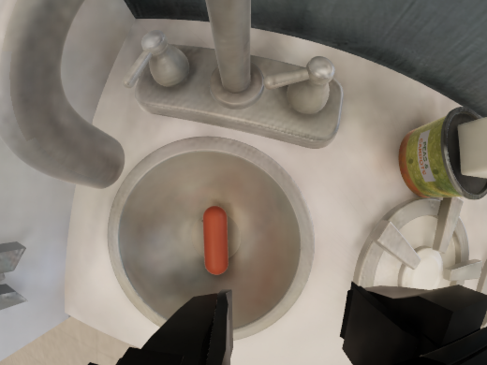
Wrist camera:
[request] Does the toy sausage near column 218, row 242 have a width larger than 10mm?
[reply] Yes.
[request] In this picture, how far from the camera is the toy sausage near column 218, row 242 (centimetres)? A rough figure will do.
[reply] 21cm, roughly.
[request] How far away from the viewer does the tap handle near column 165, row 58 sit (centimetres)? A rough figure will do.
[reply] It's roughly 14cm from the lens.
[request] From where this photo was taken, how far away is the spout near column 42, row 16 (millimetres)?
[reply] The depth is 23mm.
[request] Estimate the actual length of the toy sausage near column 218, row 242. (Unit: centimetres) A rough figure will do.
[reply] I make the toy sausage near column 218, row 242 about 6cm.
